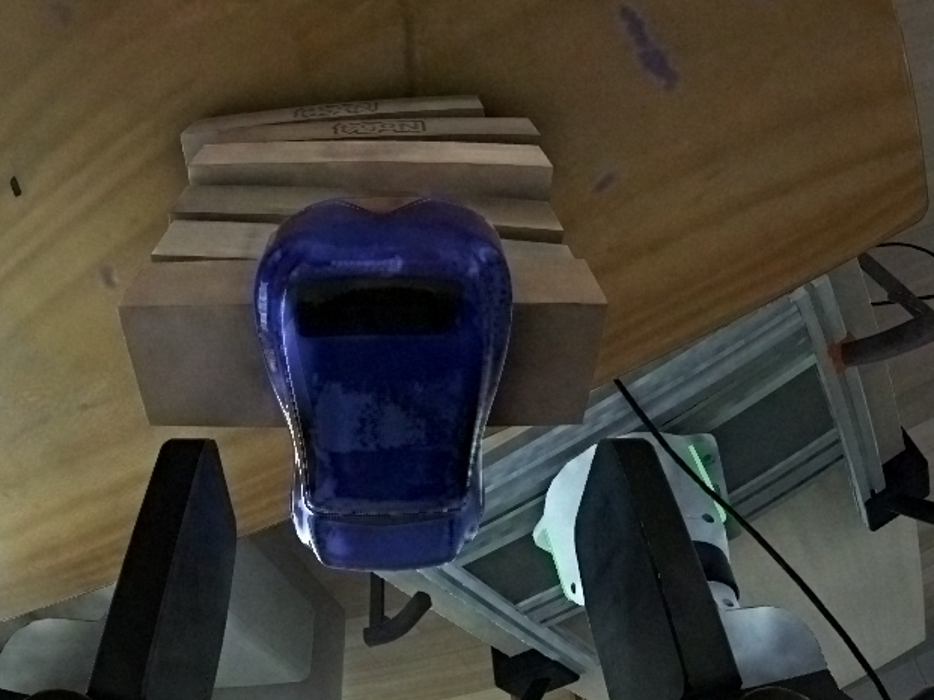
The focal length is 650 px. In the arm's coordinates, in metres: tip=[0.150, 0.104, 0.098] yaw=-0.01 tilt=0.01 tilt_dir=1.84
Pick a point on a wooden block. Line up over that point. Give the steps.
Wooden block: at (255, 163)
Where the gripper would land: (405, 403)
Offset right in the picture ~ -0.029 m
Offset up in the picture ~ 0.025 m
Picture right, in the arm's axes = (cos(yaw), sin(yaw)) = (cos(-0.01), sin(-0.01)) = (1.000, -0.010)
Picture up, in the arm's axes = (-sin(yaw), cos(yaw)) = (0.010, 1.000)
Move = offset right * picture right + offset up * picture up = -0.029 * (1.000, -0.010) + 0.025 * (0.010, 1.000) = (-0.029, 0.025) m
New position = tip + move = (0.150, 0.104) + (-0.029, 0.025) = (0.121, 0.129) m
Length of the move = sqrt((-0.029)**2 + 0.025**2) = 0.038 m
Lined up before moving (within 0.02 m)? 0.038 >= 0.02, so no
